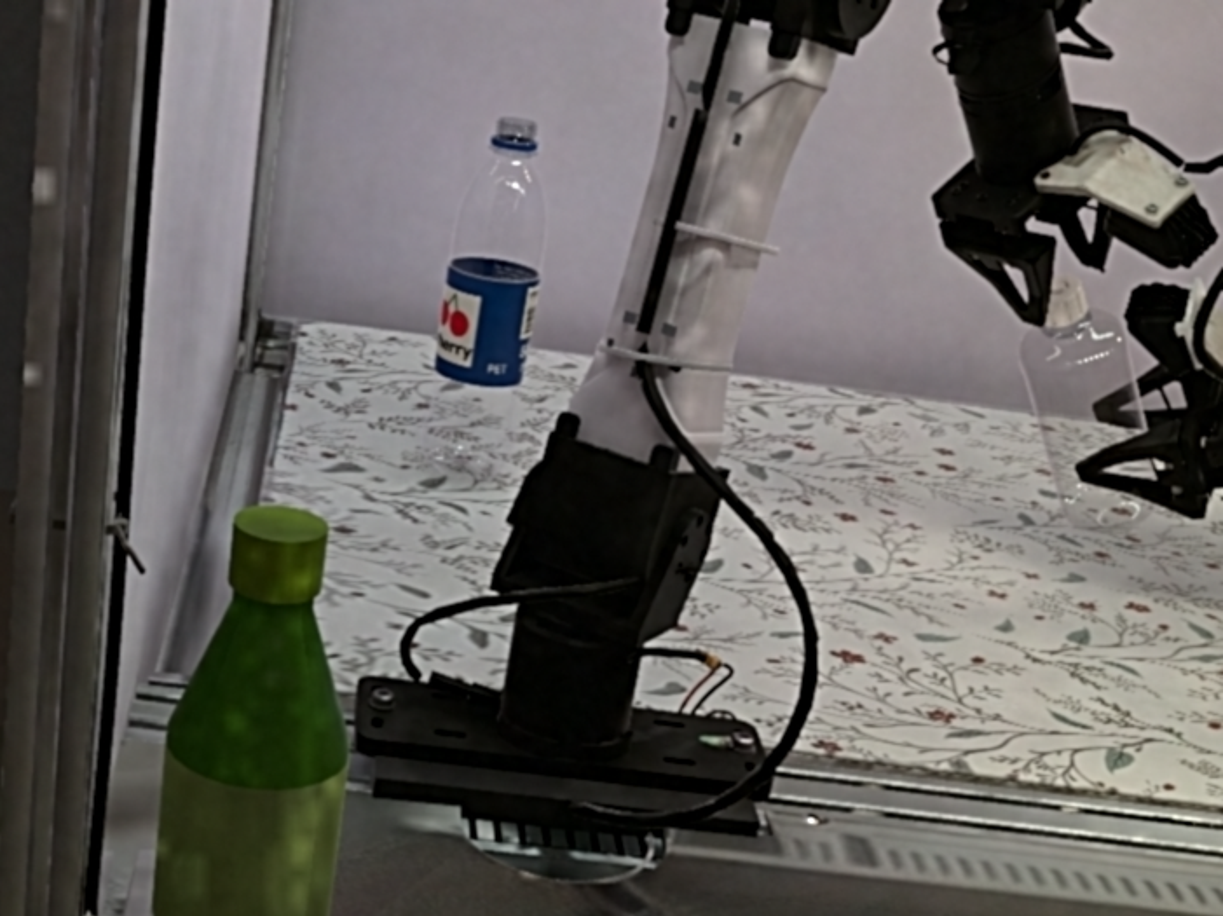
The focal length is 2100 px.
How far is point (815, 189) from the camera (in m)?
1.692
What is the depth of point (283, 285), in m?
1.735
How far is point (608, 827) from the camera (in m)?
0.980
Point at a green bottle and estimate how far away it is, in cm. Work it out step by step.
Pixel: (280, 749)
Edges: (158, 822), (338, 845)
Apparent size = sqrt((338 - 158)^2 + (845 - 822)^2) = 181 px
Physical size ≈ 5.9 cm
Distance from the camera = focal length * physical size / apparent size = 2100 * 5.9 / 181 = 68.5 cm
